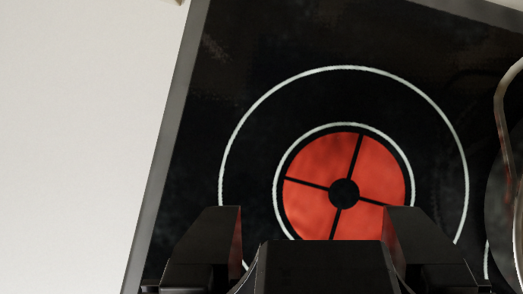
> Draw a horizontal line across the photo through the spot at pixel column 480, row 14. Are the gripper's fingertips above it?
no
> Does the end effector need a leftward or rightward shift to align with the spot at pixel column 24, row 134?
left
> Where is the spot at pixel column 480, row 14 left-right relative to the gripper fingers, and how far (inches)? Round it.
right 3
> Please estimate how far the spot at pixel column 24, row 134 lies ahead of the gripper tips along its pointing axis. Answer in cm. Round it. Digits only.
6
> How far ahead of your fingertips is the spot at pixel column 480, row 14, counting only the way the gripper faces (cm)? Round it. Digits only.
7
